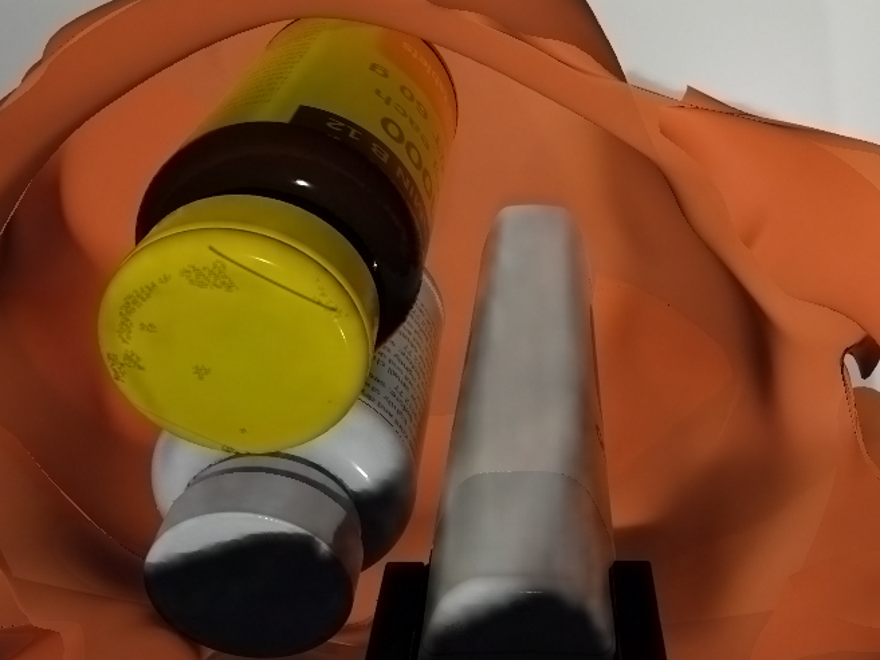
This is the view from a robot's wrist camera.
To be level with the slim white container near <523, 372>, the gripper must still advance 25 mm.
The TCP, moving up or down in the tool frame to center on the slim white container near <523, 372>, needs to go 30 mm up.
